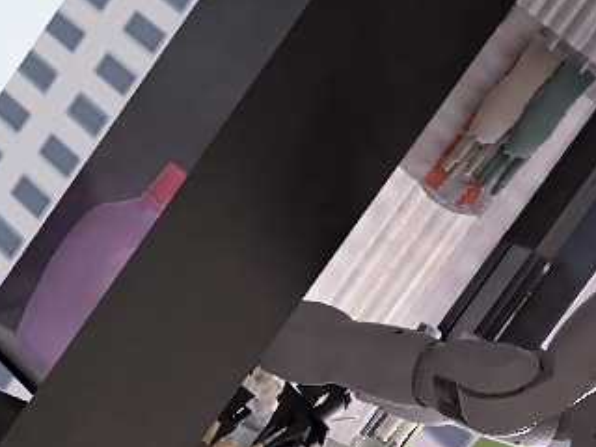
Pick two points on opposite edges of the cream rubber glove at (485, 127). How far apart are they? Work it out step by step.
Real span ≈ 24.2 cm
Edges: (448, 174), (549, 49)
Apparent span = √((549 − 448)² + (174 − 49)²) = 161 px
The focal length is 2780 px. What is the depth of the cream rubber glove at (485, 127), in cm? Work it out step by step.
Depth = focal length × real span / apparent span = 2780 × 24.2 / 161 = 417.9 cm
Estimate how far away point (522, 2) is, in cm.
468.0
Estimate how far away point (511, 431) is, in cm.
366.8
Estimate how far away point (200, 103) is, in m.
4.07
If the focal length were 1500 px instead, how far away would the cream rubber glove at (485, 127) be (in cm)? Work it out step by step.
Depth = focal length × real span / apparent span = 1500 × 24.2 / 161 = 225.5 cm
